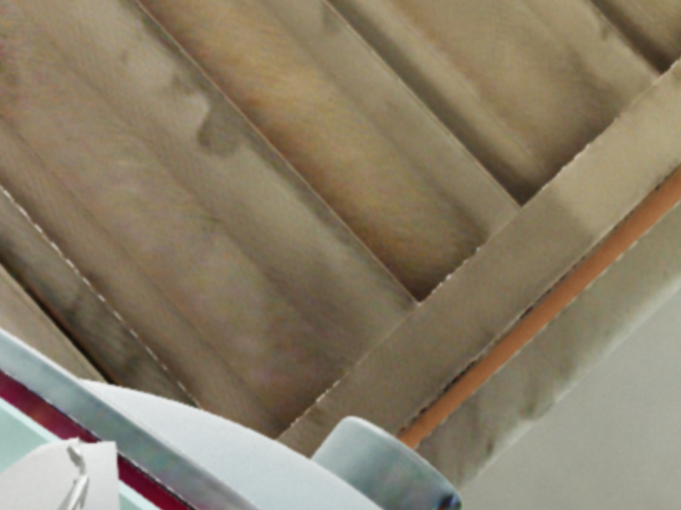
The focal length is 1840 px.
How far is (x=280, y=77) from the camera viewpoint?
556 mm

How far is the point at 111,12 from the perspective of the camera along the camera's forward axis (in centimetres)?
55.6

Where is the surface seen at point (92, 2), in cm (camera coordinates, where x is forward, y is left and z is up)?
(55.6, 7.4, 7.6)

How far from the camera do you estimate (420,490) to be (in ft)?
1.215

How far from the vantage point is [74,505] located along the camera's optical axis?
0.373ft

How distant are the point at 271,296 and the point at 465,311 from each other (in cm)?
5.7

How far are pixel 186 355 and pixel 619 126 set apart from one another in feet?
0.483

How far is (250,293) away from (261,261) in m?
0.011

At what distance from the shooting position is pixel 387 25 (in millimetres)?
567

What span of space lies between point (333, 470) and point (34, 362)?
0.265 ft

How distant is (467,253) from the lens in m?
0.543

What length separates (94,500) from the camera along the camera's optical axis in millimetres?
116

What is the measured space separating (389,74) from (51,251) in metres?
0.113

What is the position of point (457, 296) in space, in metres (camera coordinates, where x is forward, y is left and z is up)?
(0.538, -0.034, -0.012)

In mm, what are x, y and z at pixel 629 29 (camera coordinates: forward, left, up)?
(561, -89, 70)

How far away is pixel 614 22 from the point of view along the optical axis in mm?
562

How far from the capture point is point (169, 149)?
0.549 metres

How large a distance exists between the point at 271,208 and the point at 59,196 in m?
0.069
